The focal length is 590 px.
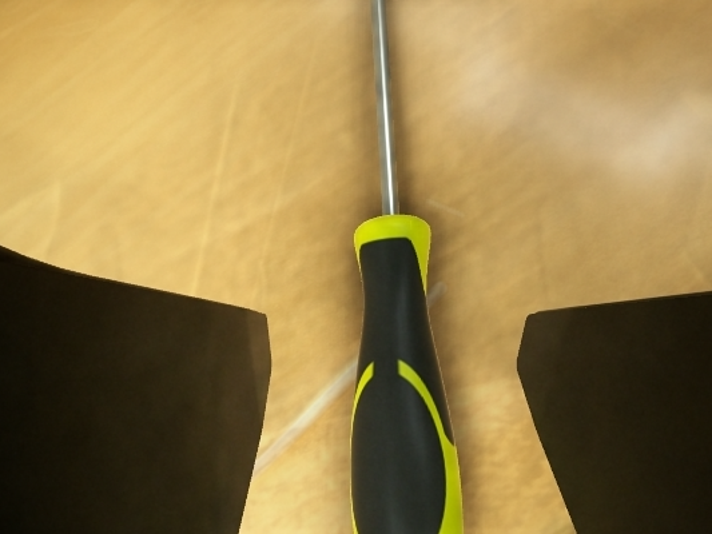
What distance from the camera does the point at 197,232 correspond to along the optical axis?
16.9 cm

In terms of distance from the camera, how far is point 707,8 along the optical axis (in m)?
0.174

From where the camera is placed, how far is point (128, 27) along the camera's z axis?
18.0cm

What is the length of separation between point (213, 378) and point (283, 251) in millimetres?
108

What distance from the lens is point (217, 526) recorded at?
0.064m

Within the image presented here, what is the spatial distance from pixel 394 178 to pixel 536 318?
80 millimetres

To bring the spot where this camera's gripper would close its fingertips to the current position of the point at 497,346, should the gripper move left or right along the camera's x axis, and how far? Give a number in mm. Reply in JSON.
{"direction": "right", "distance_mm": 32}

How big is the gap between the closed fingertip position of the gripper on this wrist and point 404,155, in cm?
8.7

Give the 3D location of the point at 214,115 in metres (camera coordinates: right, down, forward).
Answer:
(-0.042, -0.045, 0.174)

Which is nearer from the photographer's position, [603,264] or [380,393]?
[380,393]

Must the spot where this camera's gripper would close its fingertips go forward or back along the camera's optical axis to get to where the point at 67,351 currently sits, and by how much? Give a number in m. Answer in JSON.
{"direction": "back", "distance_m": 0.064}

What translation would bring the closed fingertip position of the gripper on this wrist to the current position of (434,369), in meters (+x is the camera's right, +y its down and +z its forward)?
(0.013, 0.013, 0.047)

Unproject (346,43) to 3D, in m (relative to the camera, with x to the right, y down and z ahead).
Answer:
(-0.003, -0.067, 0.176)

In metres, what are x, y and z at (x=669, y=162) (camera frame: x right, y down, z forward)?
(0.089, -0.030, 0.167)

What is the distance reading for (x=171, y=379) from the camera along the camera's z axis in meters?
0.048

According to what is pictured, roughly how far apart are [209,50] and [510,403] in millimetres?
136

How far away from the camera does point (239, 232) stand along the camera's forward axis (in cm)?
16.8

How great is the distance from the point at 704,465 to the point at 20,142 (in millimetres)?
189

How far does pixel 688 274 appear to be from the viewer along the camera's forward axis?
162 mm

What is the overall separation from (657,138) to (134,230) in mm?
153

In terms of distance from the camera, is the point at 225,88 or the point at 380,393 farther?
the point at 225,88

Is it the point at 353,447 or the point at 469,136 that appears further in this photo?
the point at 469,136

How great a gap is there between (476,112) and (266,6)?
72mm

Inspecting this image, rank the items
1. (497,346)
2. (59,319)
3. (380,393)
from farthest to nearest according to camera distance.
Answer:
(497,346) → (380,393) → (59,319)

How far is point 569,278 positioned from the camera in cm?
16.3

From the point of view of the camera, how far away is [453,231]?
16.6 cm

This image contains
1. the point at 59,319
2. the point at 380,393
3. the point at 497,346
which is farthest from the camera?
the point at 497,346
